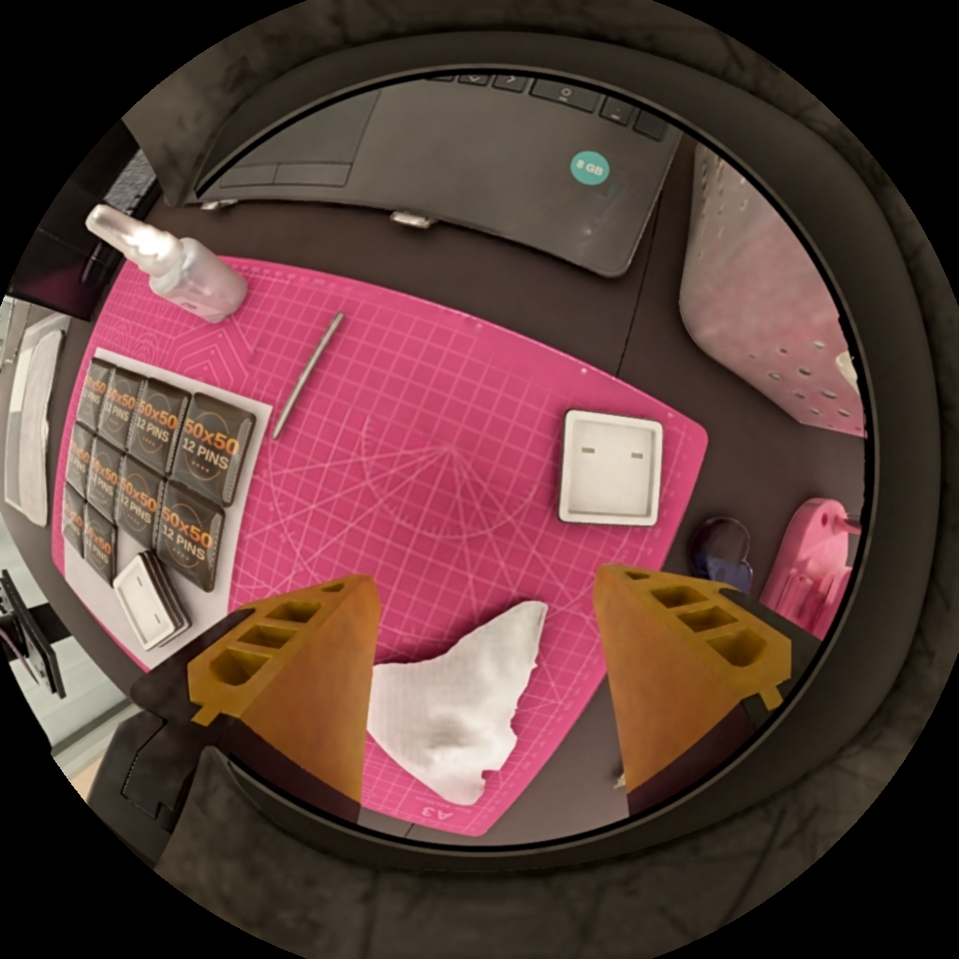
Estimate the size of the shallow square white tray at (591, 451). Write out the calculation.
True span: about 5.0 cm
Opposite edges: (606, 525), (614, 413)
Span in the image = sqrt((614 - 606)^2 + (525 - 413)^2) = 112 px
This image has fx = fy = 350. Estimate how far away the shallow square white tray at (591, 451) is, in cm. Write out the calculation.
Distance from the camera = focal length * true span / span in the image = 350 * 5.0 / 112 = 15.6 cm
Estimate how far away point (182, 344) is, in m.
0.149
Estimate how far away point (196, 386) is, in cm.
14.8
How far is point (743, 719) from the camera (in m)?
0.030
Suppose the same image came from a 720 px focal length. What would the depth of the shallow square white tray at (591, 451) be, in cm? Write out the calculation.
Distance from the camera = focal length * true span / span in the image = 720 * 5.0 / 112 = 32.1 cm
